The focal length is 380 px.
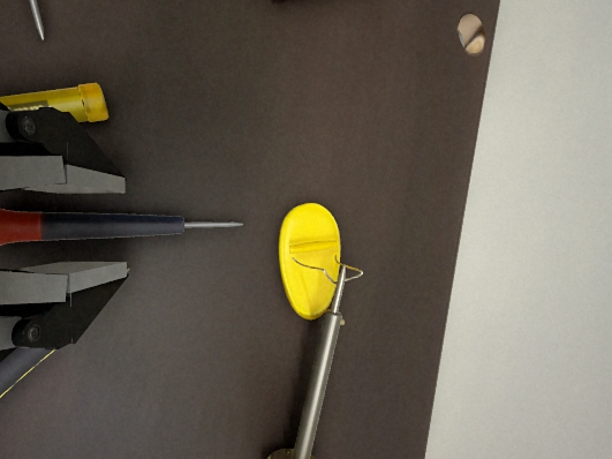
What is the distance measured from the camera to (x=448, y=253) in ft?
0.941

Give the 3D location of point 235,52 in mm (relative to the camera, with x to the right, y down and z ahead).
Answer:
(-38, -96, 208)

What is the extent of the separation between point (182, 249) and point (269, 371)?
0.087 m

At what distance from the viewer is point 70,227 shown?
15.9 cm

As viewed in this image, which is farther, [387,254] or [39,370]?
[387,254]

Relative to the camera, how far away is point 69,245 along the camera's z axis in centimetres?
17.0

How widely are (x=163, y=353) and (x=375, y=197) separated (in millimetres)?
158

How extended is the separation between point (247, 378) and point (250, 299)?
0.146 feet

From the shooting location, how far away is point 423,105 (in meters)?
0.273

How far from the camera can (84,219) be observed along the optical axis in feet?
0.534

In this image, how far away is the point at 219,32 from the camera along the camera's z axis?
0.204m

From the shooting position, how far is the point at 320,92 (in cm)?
23.4

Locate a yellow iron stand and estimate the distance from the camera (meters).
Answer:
[304,270], 0.224 meters

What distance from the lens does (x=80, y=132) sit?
121 millimetres

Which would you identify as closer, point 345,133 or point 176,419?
point 176,419

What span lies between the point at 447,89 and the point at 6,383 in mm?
308

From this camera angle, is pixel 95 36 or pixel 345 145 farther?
pixel 345 145

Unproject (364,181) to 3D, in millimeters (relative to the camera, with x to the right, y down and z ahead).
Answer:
(37, -31, 250)
